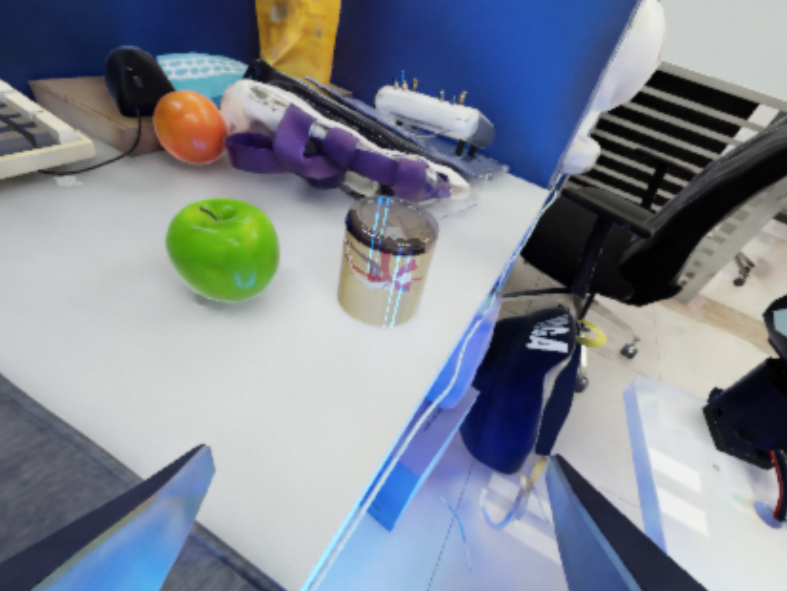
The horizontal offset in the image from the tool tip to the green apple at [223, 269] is 13.4 cm to the left.
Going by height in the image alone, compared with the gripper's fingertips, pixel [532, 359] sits higher.
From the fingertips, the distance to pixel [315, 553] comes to 14.0 cm.
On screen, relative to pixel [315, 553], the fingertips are higher.
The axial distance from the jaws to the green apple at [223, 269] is 17.8 cm.
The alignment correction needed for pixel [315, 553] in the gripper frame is 4.6 cm to the left and 12.1 cm down.
